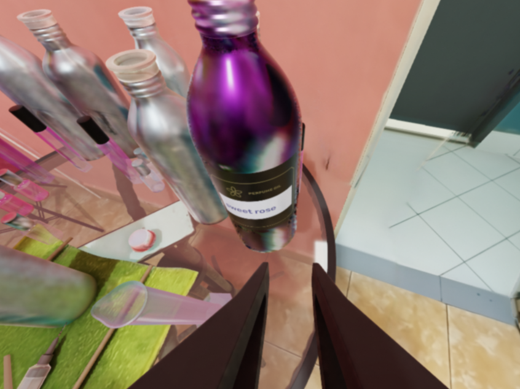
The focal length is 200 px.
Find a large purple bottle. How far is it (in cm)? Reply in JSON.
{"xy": [237, 70], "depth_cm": 11.6}
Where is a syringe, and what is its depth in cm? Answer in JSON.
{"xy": [38, 370], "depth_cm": 21.0}
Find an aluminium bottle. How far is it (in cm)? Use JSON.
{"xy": [3, 294], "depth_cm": 17.7}
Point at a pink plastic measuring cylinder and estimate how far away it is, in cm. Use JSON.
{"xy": [172, 308], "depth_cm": 14.0}
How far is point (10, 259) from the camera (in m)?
0.184
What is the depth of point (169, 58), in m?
0.262
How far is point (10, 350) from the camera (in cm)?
23.1
